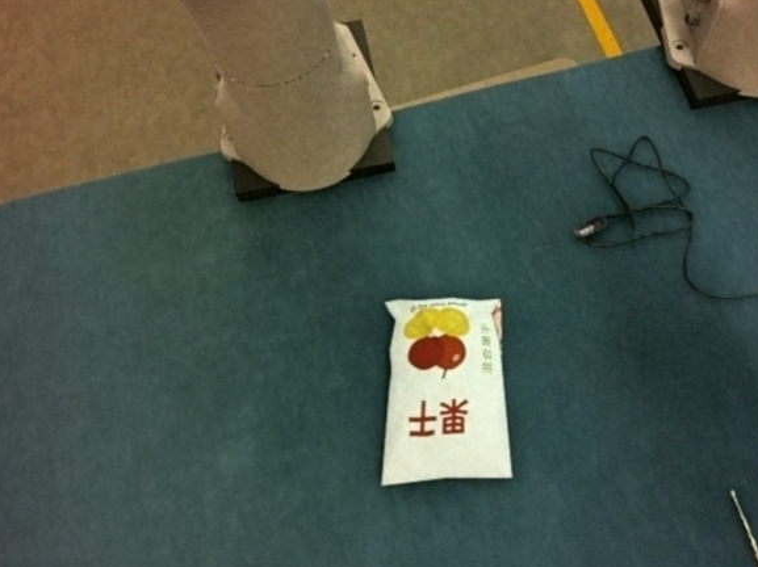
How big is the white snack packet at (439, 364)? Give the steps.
Physical size ≈ 15.7 cm
Edges: (435, 299), (447, 477)
Size in the image = √((447 - 435)² + (477 - 299)²) = 178 px
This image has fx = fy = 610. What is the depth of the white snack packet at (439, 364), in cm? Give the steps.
Distance from the camera = focal length × physical size / size in the image = 610 × 15.7 / 178 = 53.8 cm
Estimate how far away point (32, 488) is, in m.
0.555
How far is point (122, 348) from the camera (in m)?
0.600
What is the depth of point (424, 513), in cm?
53.0
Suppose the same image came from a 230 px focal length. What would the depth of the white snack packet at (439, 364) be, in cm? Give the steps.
Distance from the camera = focal length × physical size / size in the image = 230 × 15.7 / 178 = 20.3 cm
